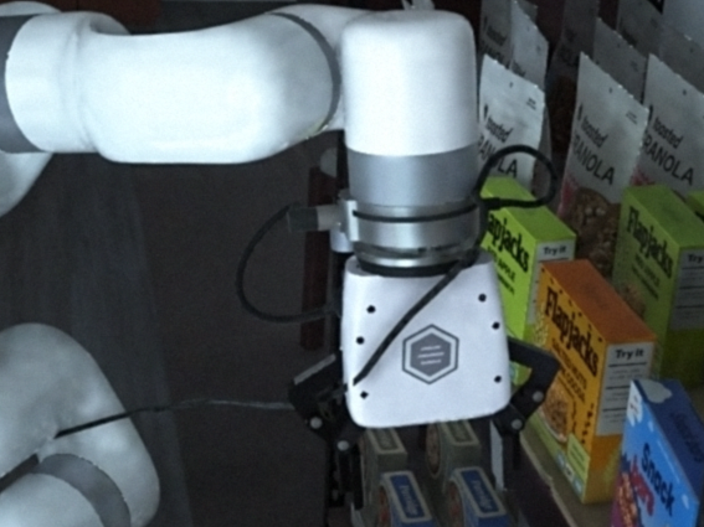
> For this image, determine the depth of point [681, 521]. Give it in centimetres. Round it. Just the number.
89
> What's the 3D distance point [681, 521] to point [576, 420] in centimetres? Round it. Just the number.
22
> Give the depth of point [456, 265] relative to the camera. Give it in centimetres. Round it. Just the number.
78
> Which lies at a shorter distance from the camera: point [576, 420] or point [164, 515]?
point [576, 420]
